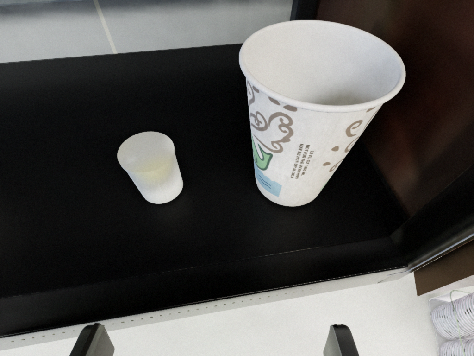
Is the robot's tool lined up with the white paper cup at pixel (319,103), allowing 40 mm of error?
Nope.

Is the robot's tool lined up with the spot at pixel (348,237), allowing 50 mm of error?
Nope.

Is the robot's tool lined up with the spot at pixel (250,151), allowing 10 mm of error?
Nope.

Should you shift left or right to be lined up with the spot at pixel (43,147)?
Left, as far as I can tell.

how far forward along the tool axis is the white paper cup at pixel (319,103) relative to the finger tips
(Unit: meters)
Around 0.140 m forward.

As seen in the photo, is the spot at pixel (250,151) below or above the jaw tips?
The spot at pixel (250,151) appears above the jaw tips in the photo.

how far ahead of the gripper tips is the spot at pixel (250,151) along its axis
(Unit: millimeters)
It's 166 mm.

